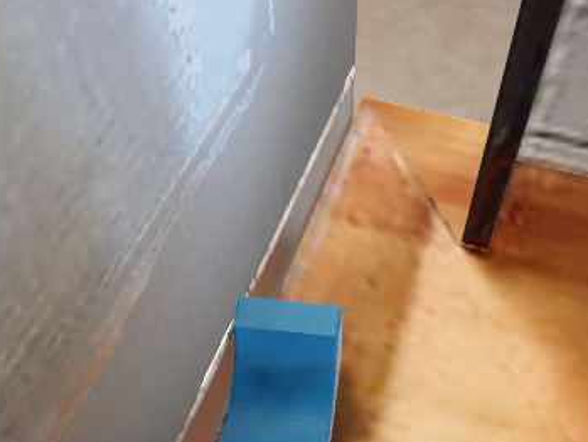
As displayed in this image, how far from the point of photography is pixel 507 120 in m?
0.215

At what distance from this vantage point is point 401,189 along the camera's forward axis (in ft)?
0.920

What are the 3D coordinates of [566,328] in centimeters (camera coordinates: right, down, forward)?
(9.0, 3.5, 24.2)

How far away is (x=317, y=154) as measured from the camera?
0.882ft

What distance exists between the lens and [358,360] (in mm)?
238

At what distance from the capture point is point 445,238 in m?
0.266

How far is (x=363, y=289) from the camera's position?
0.254 metres

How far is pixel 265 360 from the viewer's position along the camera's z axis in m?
0.218

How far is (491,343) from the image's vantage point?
0.787 feet

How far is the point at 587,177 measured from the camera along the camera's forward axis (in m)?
0.281
